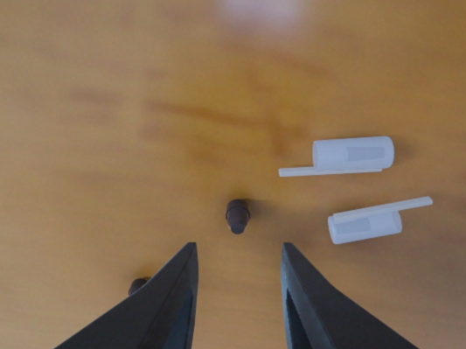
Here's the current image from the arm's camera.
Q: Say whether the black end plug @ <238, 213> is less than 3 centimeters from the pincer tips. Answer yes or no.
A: yes
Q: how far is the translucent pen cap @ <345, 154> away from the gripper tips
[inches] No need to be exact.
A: 2 inches
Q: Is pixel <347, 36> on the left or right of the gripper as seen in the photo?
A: right
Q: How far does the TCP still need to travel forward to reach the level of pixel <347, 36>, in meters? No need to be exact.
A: 0.02 meters
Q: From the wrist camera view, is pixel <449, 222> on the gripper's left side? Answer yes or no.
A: no
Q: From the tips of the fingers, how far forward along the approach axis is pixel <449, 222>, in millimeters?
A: 20 millimeters
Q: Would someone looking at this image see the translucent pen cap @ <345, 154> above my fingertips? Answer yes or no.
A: yes
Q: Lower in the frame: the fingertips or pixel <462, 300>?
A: pixel <462, 300>
